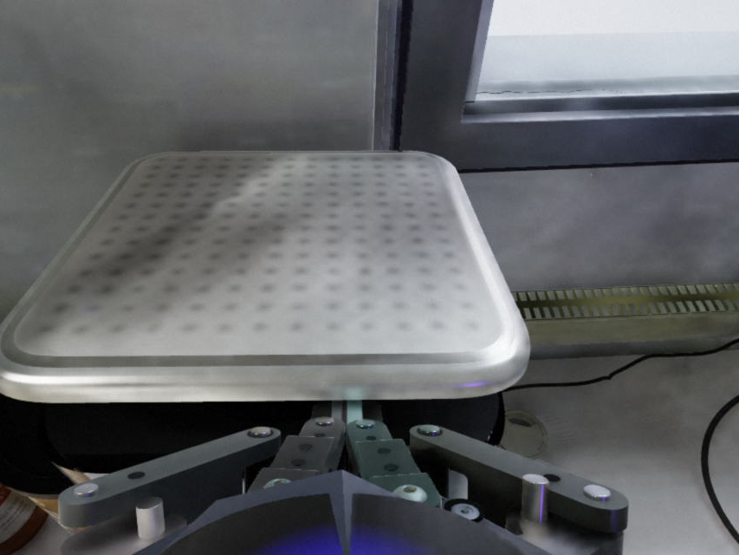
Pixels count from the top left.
the surface at (705, 516) camera depth	69.4 cm.
farther from camera (the surface at (413, 65) vs the surface at (263, 538))	The surface at (413, 65).
excess range of the surface at (58, 9) relative to the surface at (53, 322)	13.4 cm.
est. distance the surface at (53, 322) to the surface at (649, 260)	70.6 cm.
farther from lens, the surface at (649, 260) or the surface at (418, 148)	The surface at (649, 260).
